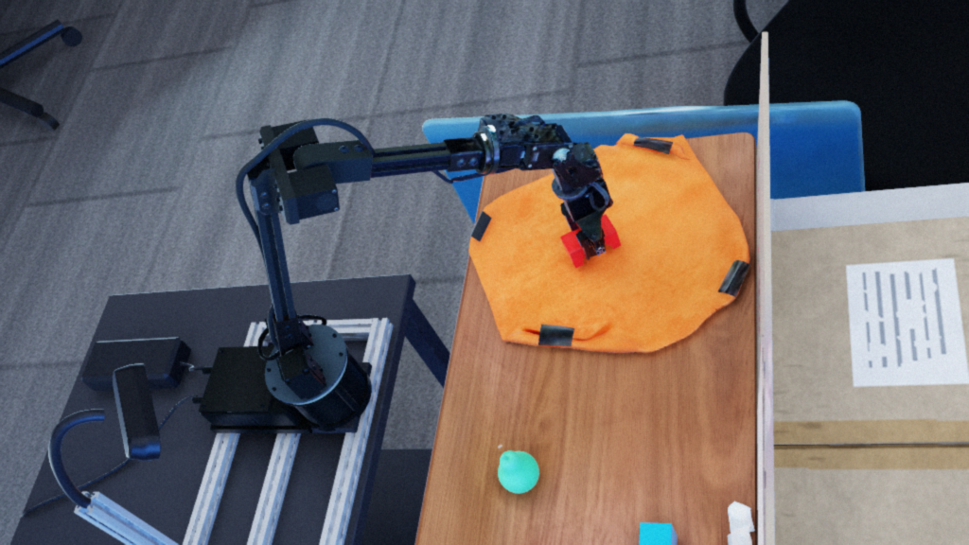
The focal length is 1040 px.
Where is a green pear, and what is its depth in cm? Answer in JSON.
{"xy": [521, 464], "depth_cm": 102.6}
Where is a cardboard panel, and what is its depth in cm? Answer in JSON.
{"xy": [766, 511], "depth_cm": 79.9}
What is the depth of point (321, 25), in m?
2.81
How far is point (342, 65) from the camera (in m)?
2.68
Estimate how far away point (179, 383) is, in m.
1.34
